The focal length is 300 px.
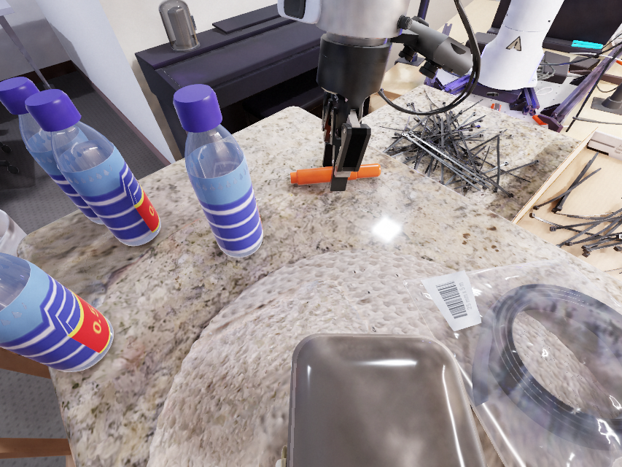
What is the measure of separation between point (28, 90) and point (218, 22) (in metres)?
1.453

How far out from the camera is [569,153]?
64.4 centimetres

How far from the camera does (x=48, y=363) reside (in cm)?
23.8

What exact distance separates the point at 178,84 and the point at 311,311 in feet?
3.969

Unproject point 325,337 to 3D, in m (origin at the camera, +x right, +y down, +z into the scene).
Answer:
(0.010, 0.076, 0.217)

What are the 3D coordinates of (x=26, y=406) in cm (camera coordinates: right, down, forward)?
(-111.5, 67.9, 110.1)

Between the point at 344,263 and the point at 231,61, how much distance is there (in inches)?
50.09

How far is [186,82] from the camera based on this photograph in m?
1.163

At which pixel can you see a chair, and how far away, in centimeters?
[34, 446], 34.8 centimeters

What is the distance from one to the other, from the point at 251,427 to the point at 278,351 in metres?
0.064

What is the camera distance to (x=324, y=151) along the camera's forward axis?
0.430 m

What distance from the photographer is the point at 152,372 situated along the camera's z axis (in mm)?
270

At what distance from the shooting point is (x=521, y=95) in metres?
0.940

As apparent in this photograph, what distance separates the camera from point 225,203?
0.275 m

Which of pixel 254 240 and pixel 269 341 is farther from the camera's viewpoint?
pixel 254 240

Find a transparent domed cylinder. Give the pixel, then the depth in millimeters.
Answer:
(183, 31), 1201 millimeters

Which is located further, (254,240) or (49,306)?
(254,240)

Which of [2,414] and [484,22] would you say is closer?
[2,414]

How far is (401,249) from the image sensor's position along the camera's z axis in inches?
13.96
